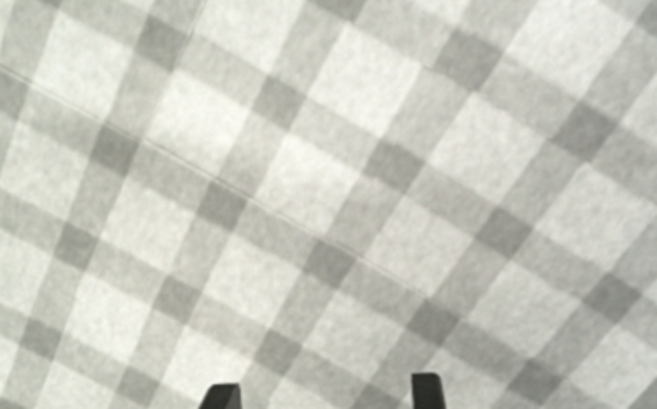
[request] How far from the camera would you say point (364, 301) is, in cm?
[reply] About 24.9 centimeters
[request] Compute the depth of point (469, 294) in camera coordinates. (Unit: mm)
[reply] About 241 millimeters
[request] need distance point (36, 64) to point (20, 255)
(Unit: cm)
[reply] About 7.0 centimeters
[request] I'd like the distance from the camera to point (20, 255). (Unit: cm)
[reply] About 27.0 centimeters
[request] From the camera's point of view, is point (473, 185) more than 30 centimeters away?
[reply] No
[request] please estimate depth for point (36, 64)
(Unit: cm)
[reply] About 24.3 centimeters
